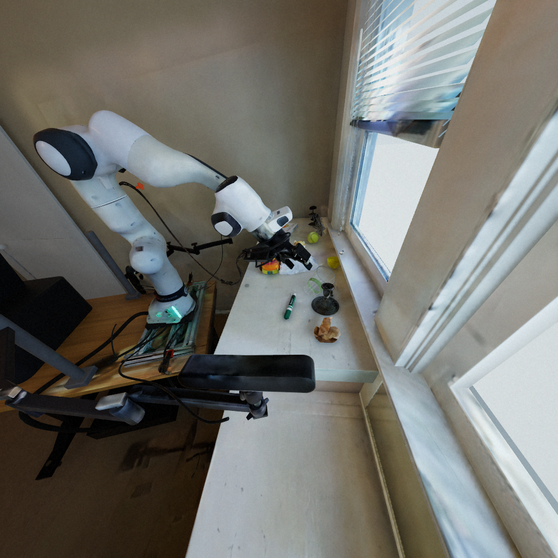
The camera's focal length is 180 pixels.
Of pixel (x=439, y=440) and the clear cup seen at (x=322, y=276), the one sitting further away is the clear cup seen at (x=322, y=276).
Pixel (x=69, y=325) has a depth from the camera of 35 inches.
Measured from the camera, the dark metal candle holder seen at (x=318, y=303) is 25 inches away.
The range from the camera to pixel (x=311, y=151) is 44 inches.
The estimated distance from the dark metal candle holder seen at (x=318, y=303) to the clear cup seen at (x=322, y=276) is 4 inches.
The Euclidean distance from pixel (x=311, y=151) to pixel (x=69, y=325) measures 65 inches.
